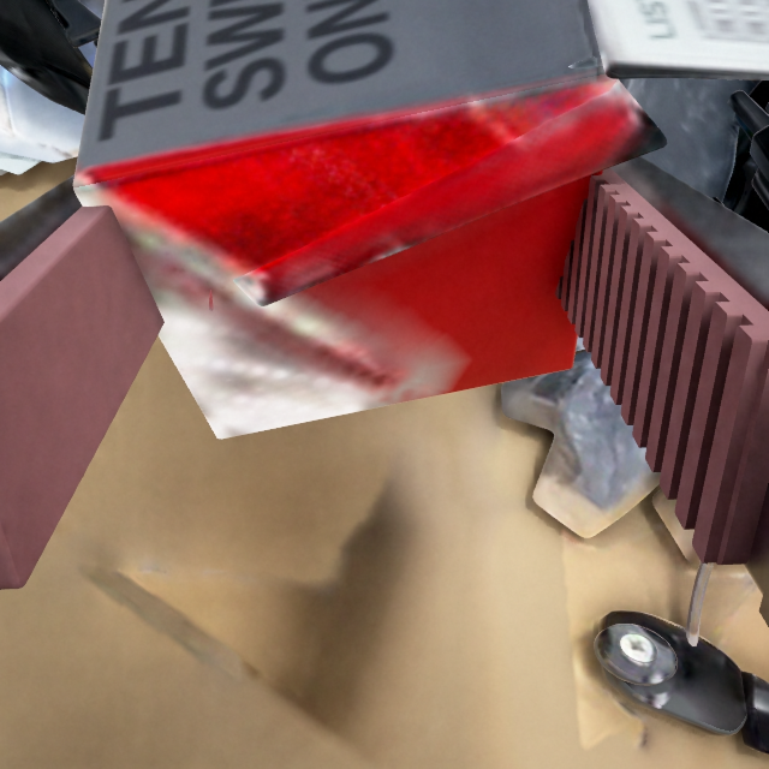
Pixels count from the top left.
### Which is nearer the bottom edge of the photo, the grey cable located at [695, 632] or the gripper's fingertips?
the grey cable located at [695, 632]

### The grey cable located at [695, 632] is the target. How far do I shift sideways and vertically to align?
right by 94 mm, then down by 140 mm

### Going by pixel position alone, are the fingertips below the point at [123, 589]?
no

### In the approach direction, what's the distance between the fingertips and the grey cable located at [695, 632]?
about 58 mm

